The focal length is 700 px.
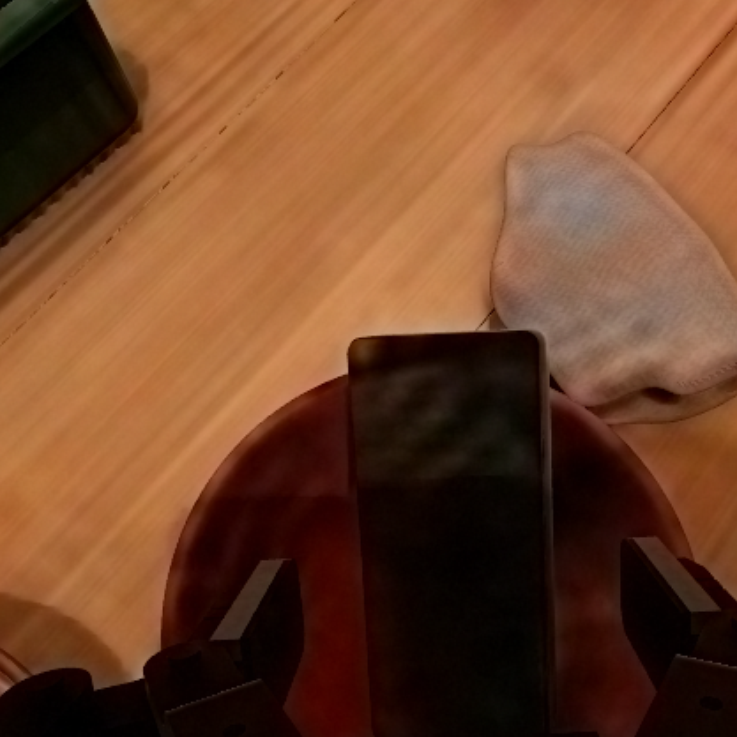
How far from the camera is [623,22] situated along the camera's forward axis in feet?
1.090

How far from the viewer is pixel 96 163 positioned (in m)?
0.342

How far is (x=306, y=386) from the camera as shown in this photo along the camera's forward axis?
27.9 cm

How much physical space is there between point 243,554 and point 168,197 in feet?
0.590

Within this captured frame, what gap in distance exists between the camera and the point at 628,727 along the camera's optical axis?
0.582 ft

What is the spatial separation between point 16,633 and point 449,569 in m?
0.168

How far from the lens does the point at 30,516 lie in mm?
274

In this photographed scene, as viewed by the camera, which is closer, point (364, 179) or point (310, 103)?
point (364, 179)

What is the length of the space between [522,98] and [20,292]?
0.236m

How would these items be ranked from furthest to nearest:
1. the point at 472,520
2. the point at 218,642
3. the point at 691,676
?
the point at 472,520
the point at 218,642
the point at 691,676

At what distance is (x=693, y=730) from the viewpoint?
0.069 meters

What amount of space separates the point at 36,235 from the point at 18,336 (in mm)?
50

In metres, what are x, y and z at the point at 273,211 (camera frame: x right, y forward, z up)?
(-0.040, 0.317, 0.068)

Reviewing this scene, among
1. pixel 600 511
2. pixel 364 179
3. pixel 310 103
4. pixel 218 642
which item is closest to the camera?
pixel 218 642

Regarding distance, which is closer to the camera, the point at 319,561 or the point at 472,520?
the point at 472,520

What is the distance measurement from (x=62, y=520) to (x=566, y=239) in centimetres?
21.9

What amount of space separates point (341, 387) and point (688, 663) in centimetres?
14.5

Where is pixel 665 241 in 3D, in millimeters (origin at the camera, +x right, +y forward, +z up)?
(111, 256, 47)

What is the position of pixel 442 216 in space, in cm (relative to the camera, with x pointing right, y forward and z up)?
(3.2, 30.2, 6.4)

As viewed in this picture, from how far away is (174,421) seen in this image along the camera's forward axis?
281 mm

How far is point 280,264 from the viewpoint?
11.99 inches

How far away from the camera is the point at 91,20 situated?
29.8cm

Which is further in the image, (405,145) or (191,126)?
(191,126)
